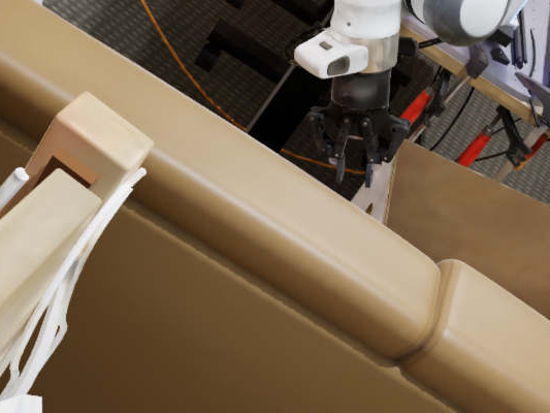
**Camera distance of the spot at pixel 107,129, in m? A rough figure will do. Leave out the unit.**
0.8

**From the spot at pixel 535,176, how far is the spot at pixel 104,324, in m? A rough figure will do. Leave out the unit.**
2.3

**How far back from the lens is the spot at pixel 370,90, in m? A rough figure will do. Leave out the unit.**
1.5

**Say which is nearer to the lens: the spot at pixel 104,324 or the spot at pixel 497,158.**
spot at pixel 104,324

